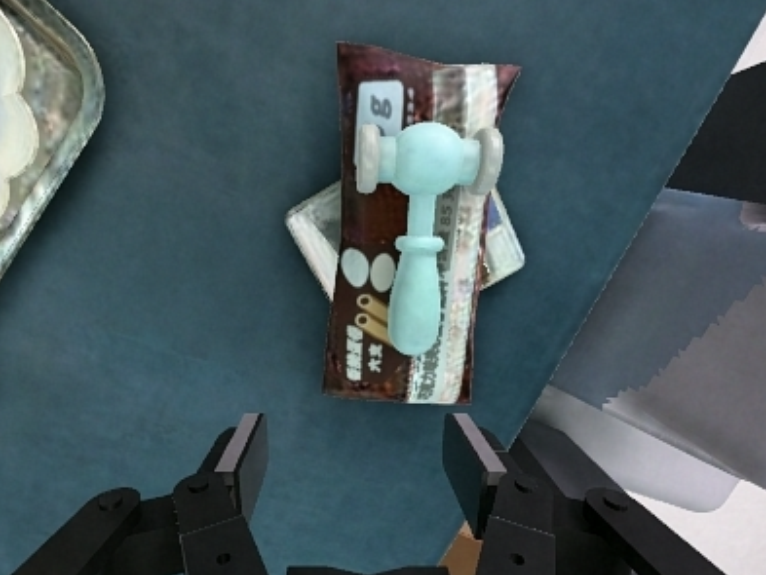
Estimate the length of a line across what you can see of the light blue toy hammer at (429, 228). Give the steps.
Physical size: about 11.6 cm
Opposite edges: (429, 123), (429, 348)
Size in the image = 348 - 123 = 225 px
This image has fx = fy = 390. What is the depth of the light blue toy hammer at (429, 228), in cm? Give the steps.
Distance from the camera = focal length * physical size / size in the image = 390 * 11.6 / 225 = 20.1 cm
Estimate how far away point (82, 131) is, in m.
0.23
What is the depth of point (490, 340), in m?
0.28
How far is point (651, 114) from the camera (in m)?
0.24
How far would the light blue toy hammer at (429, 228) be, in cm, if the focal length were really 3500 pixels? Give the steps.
Distance from the camera = focal length * physical size / size in the image = 3500 * 11.6 / 225 = 180.4 cm
